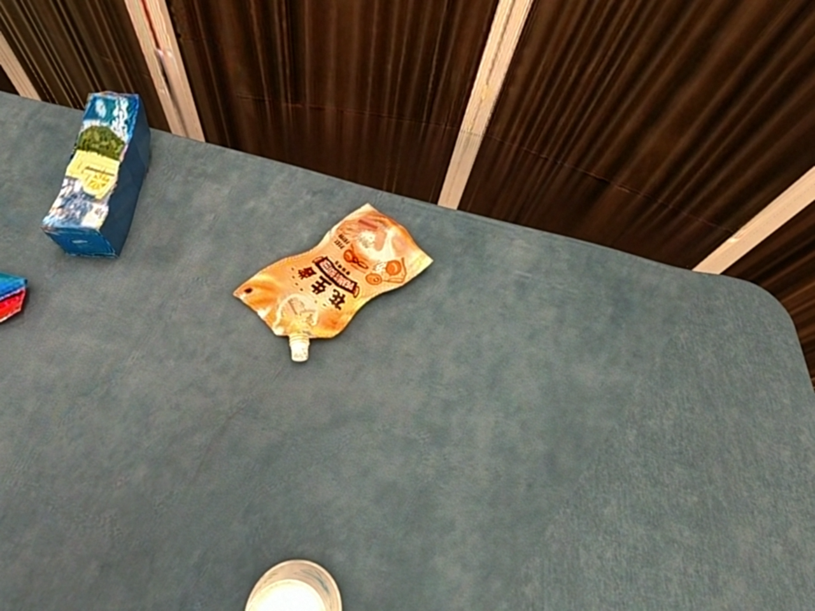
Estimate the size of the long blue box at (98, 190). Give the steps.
Real size ≈ 18.8 cm
Endpoints: (74, 255), (134, 94)
Apparent size = √((134 − 74)² + (255 − 94)²) = 172 px
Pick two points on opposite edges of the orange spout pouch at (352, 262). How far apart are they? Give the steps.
Real size ≈ 17.9 cm
Endpoints: (268, 325), (401, 226)
Apparent size = √((401 − 268)² + (325 − 226)²) = 166 px
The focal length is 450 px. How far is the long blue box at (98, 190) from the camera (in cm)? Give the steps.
Depth = focal length × real size ÷ apparent size = 450 × 18.8 ÷ 172 = 49.2 cm
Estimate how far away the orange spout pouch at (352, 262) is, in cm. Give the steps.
Depth = focal length × real size ÷ apparent size = 450 × 17.9 ÷ 166 = 48.5 cm
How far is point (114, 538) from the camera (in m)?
0.358
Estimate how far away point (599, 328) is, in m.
0.527
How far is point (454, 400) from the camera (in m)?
0.457
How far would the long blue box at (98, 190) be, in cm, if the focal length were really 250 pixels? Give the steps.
Depth = focal length × real size ÷ apparent size = 250 × 18.8 ÷ 172 = 27.3 cm
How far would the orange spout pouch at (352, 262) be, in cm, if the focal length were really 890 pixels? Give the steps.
Depth = focal length × real size ÷ apparent size = 890 × 17.9 ÷ 166 = 96.0 cm
